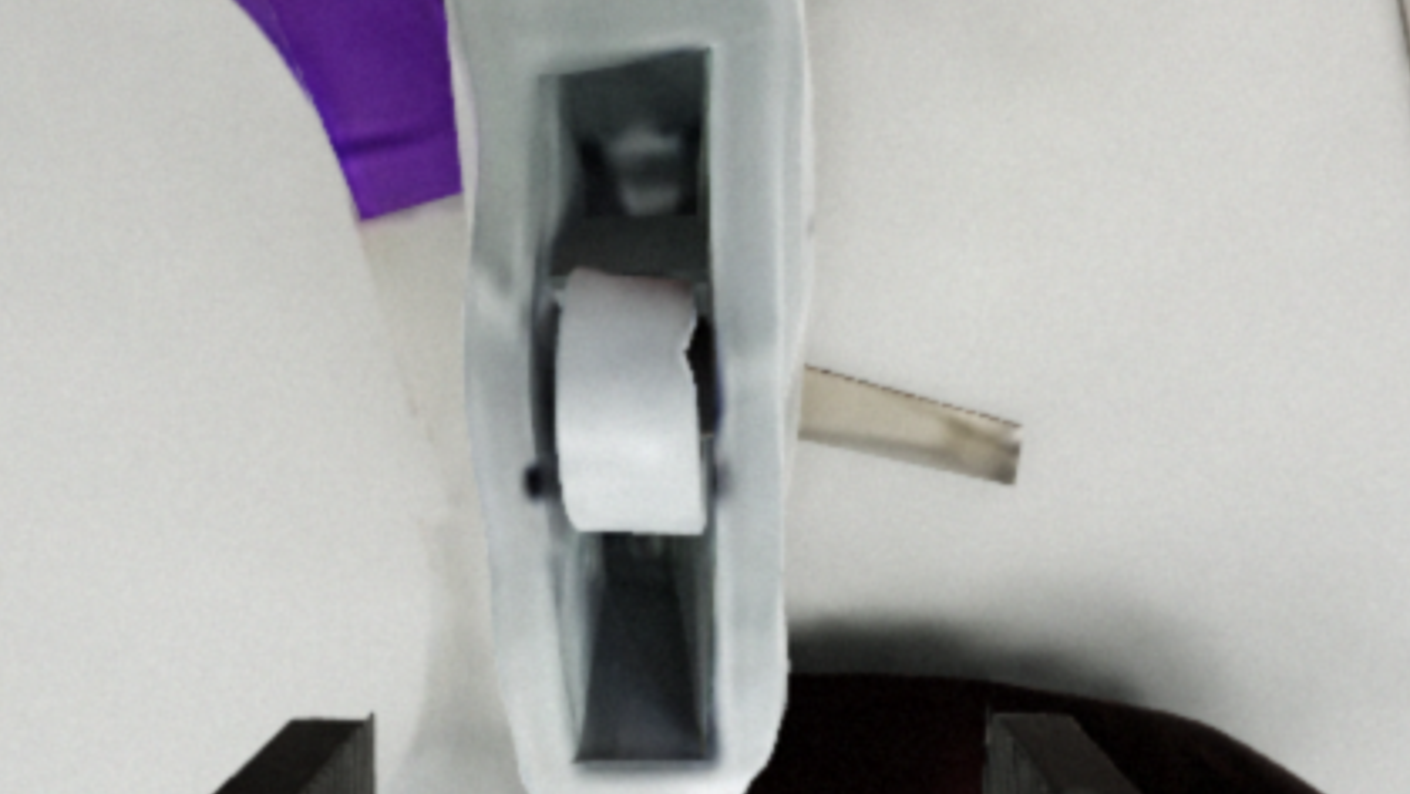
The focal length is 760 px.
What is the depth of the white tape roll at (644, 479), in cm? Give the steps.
Physical span ≈ 4.3 cm
Edge pixels: (634, 275), (634, 530)
Span in the image = 530 - 275 = 255 px
Depth = focal length × physical span / span in the image = 760 × 4.3 / 255 = 12.8 cm
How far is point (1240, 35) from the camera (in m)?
0.186
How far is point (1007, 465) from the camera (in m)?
0.232
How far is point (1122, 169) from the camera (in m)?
0.198
